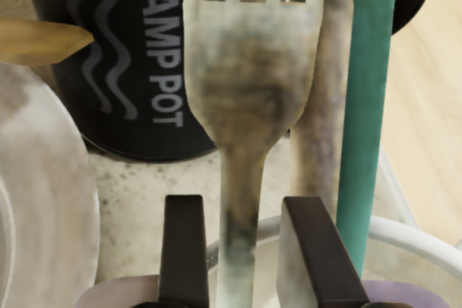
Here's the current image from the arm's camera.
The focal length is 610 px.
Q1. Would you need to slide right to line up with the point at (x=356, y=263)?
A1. yes

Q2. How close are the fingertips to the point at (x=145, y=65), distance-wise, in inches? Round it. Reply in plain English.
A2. approx 4 inches

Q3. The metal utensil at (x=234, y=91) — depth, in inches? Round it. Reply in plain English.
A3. Roughly 5 inches from the viewpoint.

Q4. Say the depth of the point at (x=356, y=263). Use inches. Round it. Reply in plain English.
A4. Estimated at 6 inches.

